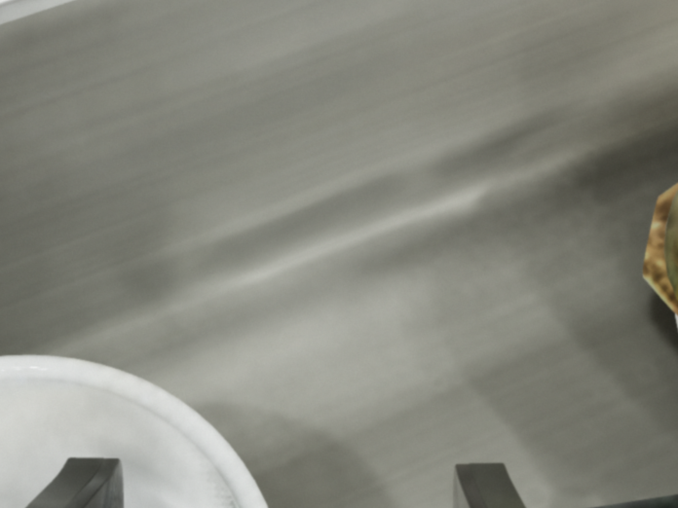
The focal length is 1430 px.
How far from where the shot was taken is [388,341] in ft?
1.155

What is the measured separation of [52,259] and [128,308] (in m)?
0.029

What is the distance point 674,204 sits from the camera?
29.8 cm

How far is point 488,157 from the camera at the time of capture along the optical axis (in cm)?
33.8

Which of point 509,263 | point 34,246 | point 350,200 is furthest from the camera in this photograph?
point 509,263

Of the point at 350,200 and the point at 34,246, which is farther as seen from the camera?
the point at 350,200

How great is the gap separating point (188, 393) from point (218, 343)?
0.014 meters

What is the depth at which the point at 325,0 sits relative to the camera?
0.896 ft

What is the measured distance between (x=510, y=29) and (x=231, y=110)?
0.064m

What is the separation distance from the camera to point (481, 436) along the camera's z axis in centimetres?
34.4

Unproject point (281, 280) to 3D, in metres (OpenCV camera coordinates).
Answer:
(-0.014, 0.006, 0.337)

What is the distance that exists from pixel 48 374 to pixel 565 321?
0.166 metres

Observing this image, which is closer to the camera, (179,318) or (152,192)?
(152,192)

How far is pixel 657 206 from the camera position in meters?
0.302

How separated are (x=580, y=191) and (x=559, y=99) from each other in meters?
0.036

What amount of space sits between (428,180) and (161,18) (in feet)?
0.316

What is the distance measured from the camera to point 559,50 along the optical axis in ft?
1.043

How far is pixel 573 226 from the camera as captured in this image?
36.3 centimetres

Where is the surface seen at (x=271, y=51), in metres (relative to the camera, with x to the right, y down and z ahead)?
(-0.013, -0.040, 0.277)

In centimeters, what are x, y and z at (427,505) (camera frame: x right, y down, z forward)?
(2.1, 5.9, 33.4)

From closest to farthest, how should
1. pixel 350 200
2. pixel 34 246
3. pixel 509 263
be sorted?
1. pixel 34 246
2. pixel 350 200
3. pixel 509 263

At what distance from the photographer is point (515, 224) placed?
1.173ft

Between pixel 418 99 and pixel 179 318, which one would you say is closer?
pixel 418 99
